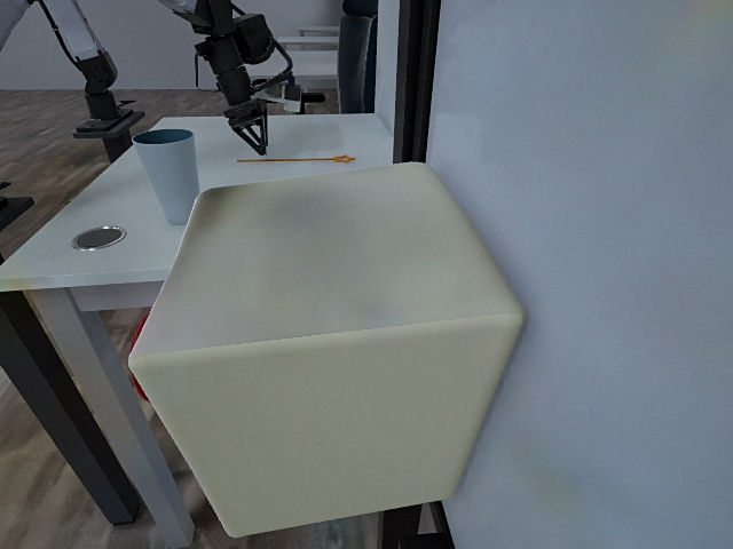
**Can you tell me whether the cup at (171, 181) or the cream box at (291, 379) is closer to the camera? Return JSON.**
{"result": "cream box"}

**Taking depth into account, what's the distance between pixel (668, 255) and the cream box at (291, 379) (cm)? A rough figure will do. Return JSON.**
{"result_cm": 8}

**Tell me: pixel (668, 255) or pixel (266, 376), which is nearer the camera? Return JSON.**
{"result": "pixel (668, 255)"}

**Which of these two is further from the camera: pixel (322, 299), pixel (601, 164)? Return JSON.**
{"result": "pixel (322, 299)"}

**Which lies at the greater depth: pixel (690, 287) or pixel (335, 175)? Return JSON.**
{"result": "pixel (335, 175)"}

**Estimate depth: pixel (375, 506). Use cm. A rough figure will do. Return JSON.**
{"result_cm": 15}

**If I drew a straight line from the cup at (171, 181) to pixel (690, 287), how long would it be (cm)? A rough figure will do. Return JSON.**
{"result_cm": 61}

